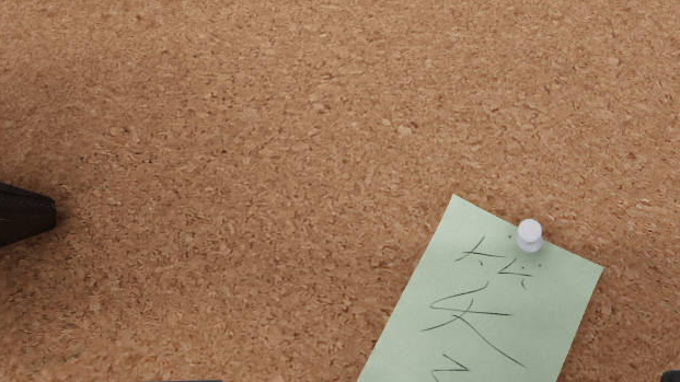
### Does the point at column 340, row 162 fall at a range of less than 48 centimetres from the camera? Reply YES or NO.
YES

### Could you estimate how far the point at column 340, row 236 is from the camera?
18.5 centimetres

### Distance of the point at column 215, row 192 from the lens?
19.9 centimetres

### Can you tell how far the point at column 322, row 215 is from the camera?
18.9 centimetres

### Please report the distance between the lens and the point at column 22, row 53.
23.2 centimetres

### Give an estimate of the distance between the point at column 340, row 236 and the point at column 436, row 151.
4.2 centimetres

